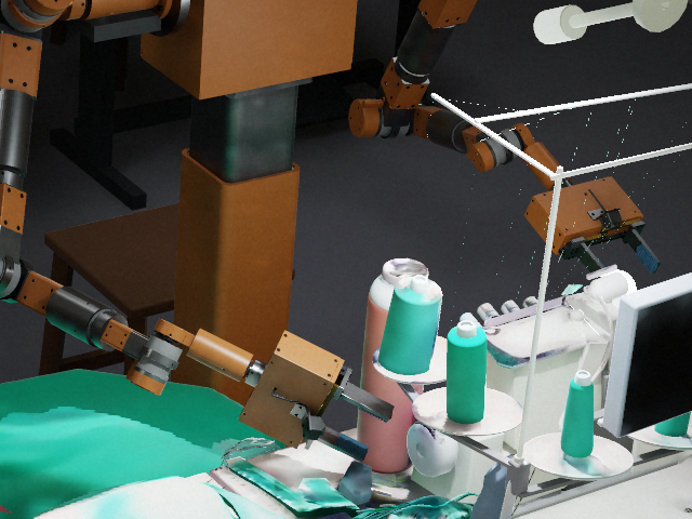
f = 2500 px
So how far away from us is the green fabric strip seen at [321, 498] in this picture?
3.27 metres
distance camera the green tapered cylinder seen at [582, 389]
2.91 metres
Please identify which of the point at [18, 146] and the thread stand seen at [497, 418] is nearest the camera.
The thread stand seen at [497, 418]
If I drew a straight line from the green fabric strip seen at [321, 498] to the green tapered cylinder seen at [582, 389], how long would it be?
0.50 metres
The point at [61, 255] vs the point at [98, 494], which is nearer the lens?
The point at [98, 494]
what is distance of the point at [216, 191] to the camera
3.76 metres
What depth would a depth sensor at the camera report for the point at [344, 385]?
3.20 metres
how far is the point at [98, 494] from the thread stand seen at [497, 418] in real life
0.49 metres
